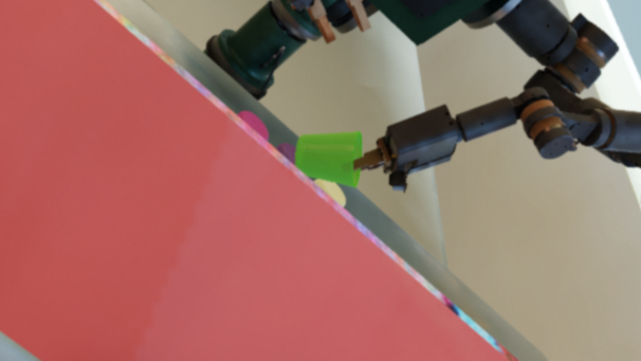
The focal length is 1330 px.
depth to the point at column 617, row 156 - 2.2 m
the green plastic cup at pixel column 321, row 154 distance from lens - 1.8 m
the point at column 562, row 21 camera depth - 2.3 m
the point at column 424, row 18 depth from viewpoint - 2.3 m
the point at column 435, row 28 z distance from camera - 2.3 m
the point at column 266, row 56 camera range - 2.4 m
the point at column 253, row 17 distance to camera - 2.4 m
